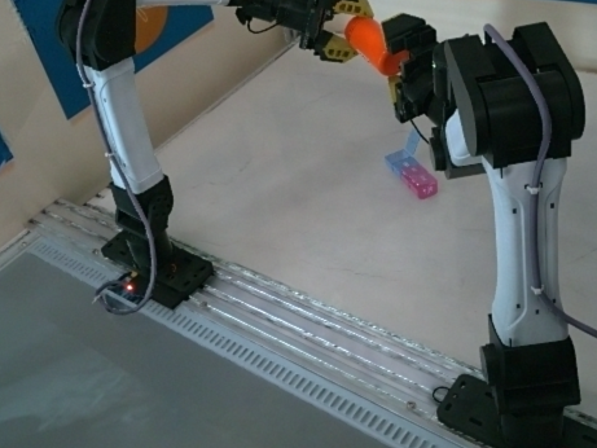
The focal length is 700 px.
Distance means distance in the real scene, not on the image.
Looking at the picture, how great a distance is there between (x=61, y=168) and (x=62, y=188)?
39 mm

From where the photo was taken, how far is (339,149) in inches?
50.88

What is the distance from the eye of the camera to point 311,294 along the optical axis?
1.029 m

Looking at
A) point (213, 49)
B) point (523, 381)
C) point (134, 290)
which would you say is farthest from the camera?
point (213, 49)

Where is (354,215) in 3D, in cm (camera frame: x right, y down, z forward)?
(9.0, -1.4, 114.5)

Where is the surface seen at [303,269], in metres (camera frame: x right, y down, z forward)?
(0.008, 0.070, 1.071)

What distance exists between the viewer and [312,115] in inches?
54.98

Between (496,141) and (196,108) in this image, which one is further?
(196,108)

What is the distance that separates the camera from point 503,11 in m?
1.380

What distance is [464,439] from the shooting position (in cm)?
81.5

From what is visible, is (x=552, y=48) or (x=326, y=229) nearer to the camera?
(x=552, y=48)

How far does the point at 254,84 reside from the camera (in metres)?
1.536

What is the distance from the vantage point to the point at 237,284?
3.543 feet

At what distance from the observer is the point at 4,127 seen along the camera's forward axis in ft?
3.903

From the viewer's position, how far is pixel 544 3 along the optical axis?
1320 mm

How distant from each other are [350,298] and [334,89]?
589mm

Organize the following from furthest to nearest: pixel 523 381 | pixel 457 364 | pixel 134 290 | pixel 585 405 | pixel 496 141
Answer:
1. pixel 134 290
2. pixel 457 364
3. pixel 585 405
4. pixel 523 381
5. pixel 496 141

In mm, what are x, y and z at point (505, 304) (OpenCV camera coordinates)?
(200, 78, 689)

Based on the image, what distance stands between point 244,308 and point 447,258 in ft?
1.007

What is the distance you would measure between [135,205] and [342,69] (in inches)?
27.54

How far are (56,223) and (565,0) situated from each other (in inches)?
39.86

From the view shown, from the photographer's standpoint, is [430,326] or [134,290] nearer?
[430,326]

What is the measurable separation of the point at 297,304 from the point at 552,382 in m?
0.394
